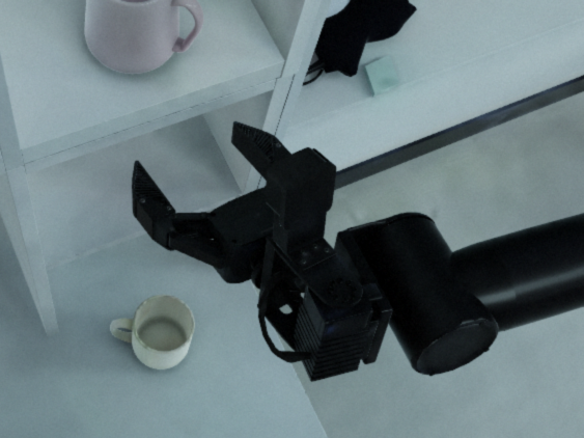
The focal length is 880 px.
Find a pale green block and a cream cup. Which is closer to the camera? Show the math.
Pale green block: pixel (383, 69), depth ≈ 185.9 cm
Cream cup: pixel (154, 317), depth ≈ 125.7 cm
Depths: 125.7 < 185.9
Answer: cream cup
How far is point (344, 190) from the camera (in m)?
2.24
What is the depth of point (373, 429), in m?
2.00
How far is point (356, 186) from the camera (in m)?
2.25
